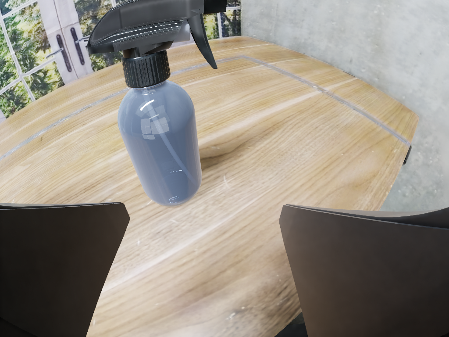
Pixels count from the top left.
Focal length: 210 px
Prompt: Relative to the hand, does the spray bottle fall on the left or right?
Response: left

Prompt: does the gripper need to shift left to line up with the spot at pixel (105, 30)
Response: Yes

Prompt: On which side, left or right, of the fingers is the spot at pixel (280, 207)?
Response: right

Prompt: find the forward offset of the spray bottle from the fingertips along the gripper's axis
Give it in cm. Just the number.
Response: 5.6

Prompt: Do I correct left or right to get aligned with the spot at pixel (358, 134)?
Response: right

Prompt: Along the gripper's pointing direction, how far is the fingertip plane from the spot at pixel (358, 134)? Give it in cm. Just the number.
Response: 20.5

Prompt: Along the tool's pointing axis, how far past the tip is the spot at pixel (280, 207)? Give it in cm. Just the number.
Response: 7.8

